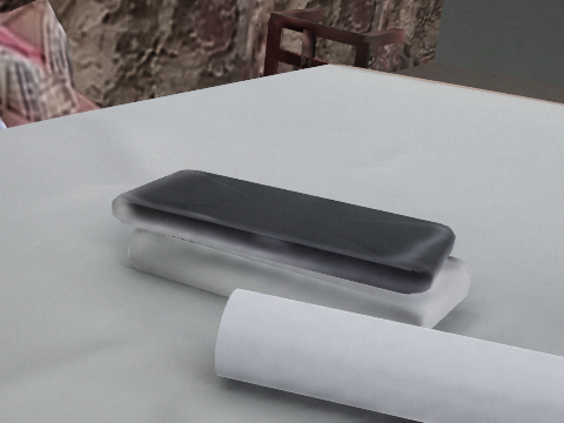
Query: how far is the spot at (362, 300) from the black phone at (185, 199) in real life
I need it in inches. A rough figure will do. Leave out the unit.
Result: 4
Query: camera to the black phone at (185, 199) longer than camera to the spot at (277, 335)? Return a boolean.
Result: True
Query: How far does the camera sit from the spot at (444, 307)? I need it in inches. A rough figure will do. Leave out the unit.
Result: 18
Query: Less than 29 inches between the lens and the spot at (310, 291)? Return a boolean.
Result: True
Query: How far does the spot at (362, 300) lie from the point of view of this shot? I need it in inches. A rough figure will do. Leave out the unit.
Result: 17
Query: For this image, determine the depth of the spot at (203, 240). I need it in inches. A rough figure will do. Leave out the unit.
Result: 18
